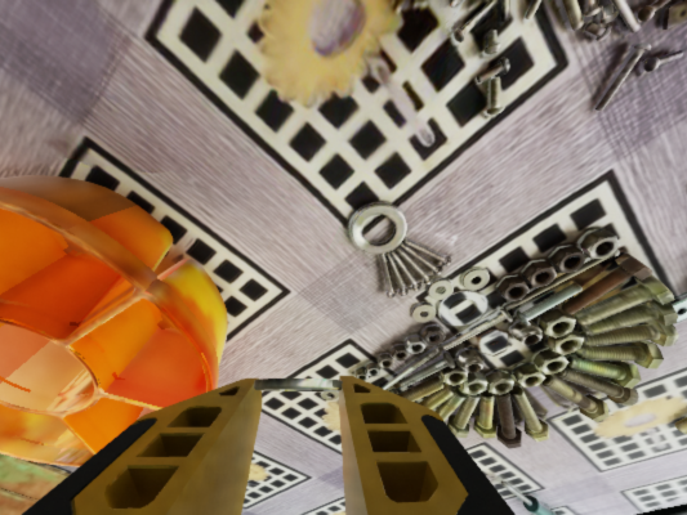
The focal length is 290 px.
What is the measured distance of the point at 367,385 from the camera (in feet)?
0.315

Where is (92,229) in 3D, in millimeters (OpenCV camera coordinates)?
(-102, -11, 110)

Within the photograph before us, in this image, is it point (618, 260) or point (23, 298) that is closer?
point (23, 298)

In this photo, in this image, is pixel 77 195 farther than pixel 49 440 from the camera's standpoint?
No

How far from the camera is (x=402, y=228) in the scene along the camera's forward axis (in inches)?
6.26

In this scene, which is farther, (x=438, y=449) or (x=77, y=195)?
(x=77, y=195)

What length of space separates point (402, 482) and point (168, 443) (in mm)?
57

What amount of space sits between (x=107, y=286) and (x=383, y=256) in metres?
0.160

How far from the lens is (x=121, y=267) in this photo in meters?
0.111

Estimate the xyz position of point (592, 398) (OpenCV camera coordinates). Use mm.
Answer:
(196, 112, 239)

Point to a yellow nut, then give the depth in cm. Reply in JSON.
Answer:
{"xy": [563, 323], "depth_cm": 19.6}

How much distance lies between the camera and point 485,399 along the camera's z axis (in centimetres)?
23.2

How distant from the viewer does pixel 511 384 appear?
0.729ft

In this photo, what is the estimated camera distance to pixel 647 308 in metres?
0.183

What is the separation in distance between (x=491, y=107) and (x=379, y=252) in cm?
8.6

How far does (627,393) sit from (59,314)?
1.195ft

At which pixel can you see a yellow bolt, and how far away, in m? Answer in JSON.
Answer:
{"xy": [598, 310], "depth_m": 0.185}

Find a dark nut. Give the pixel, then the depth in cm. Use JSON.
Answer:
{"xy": [589, 245], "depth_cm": 16.3}

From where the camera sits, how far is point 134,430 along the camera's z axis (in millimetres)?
70

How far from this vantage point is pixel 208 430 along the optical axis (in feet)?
0.231
